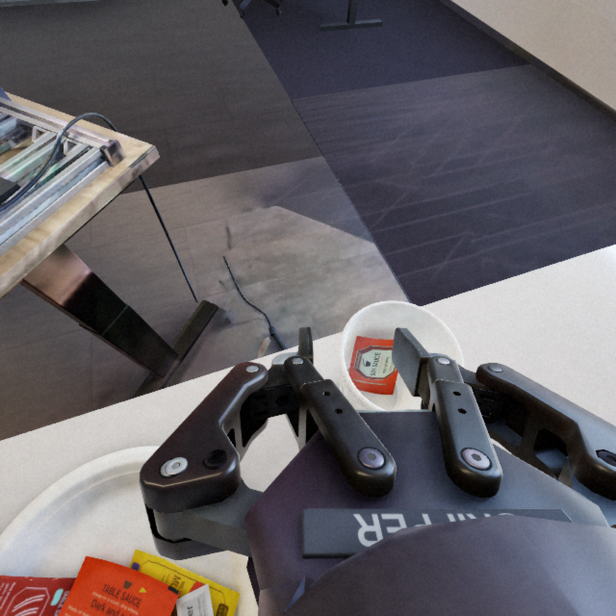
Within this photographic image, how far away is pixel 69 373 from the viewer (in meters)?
1.155

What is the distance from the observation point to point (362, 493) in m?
0.067

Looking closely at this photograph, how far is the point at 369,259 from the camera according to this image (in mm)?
1486

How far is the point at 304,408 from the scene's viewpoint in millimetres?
99

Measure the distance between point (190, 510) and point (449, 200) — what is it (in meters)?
1.982

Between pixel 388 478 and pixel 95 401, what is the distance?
1367mm

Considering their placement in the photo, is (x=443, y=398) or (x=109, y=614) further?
(x=109, y=614)

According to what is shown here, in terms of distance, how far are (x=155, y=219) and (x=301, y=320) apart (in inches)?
38.66

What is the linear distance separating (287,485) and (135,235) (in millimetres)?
1738

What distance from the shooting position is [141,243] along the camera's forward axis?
1483 millimetres

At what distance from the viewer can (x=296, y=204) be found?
1.656 m

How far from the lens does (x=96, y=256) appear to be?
1433 mm

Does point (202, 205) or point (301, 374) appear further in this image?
point (202, 205)

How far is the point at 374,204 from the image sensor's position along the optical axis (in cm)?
167.9

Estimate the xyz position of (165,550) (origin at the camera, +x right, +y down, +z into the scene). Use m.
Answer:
(-0.037, 0.062, 0.075)

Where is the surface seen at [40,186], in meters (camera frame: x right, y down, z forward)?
(-0.454, -0.207, 0.495)

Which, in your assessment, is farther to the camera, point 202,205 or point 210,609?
point 202,205

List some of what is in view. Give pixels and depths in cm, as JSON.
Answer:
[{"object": "yellow sachet", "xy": [166, 572], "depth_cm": 22.9}]
